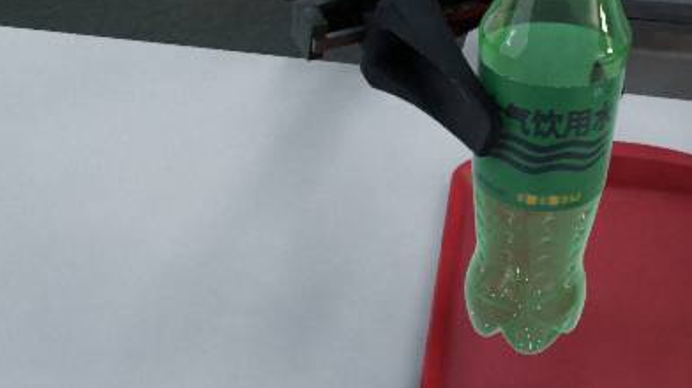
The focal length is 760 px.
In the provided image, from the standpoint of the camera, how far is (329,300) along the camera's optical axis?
19.52 inches

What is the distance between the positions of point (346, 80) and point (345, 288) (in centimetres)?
29.8

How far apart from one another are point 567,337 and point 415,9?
9.50 inches

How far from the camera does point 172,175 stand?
2.034 feet

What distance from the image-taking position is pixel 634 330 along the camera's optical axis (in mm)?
457

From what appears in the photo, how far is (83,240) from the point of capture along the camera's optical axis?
0.556 m

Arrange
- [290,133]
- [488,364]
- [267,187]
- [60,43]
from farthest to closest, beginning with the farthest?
[60,43]
[290,133]
[267,187]
[488,364]

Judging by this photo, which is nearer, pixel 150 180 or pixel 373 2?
pixel 373 2

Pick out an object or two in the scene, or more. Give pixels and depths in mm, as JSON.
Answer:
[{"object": "green bottle", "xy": [546, 43], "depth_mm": 282}]

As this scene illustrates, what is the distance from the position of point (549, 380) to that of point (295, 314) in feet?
0.539

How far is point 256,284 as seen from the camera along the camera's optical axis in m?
0.511

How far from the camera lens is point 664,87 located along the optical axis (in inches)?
40.77

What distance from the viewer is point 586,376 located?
43.0 centimetres

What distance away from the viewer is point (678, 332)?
1.491 ft

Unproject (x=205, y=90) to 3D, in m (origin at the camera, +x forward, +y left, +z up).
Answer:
(0.735, 0.132, 0.097)

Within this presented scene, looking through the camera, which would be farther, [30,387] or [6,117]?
[6,117]

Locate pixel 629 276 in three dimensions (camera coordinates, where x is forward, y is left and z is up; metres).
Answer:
(0.498, -0.193, -0.056)

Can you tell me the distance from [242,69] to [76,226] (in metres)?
0.265
